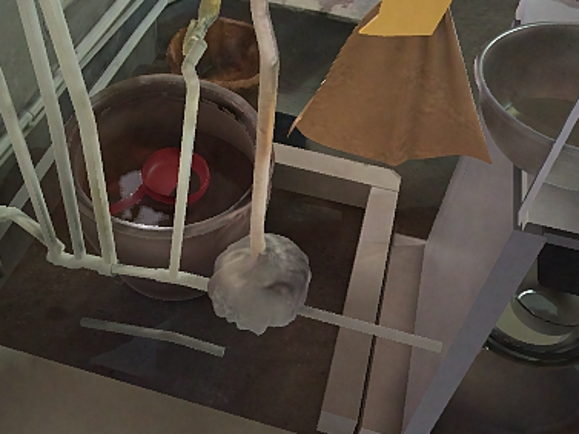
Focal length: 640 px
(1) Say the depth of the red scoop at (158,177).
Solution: About 157 cm from the camera.
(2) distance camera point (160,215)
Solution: Approximately 150 cm.
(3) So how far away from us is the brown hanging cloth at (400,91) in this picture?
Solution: It's 81 cm away.
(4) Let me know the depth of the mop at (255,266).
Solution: 116 cm.
